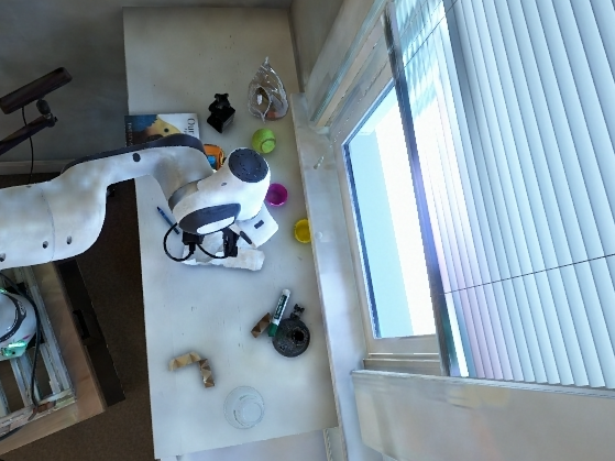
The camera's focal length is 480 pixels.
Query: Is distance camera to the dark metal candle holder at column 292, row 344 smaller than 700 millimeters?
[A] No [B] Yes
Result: A
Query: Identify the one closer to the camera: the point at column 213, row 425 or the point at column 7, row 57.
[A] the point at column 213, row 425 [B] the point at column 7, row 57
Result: A
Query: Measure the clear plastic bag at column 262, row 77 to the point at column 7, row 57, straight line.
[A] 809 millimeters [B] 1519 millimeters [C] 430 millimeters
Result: A
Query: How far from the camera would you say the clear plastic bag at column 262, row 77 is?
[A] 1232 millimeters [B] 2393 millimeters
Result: A
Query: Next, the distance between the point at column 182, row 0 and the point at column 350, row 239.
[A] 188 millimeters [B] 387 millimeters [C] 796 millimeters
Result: C
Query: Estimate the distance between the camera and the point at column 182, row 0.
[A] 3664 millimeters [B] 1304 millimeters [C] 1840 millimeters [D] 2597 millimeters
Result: B
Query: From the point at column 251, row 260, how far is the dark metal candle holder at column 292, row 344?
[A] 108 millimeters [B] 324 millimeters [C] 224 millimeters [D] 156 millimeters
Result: C
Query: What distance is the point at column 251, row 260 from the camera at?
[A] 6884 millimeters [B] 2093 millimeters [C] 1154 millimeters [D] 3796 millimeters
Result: C
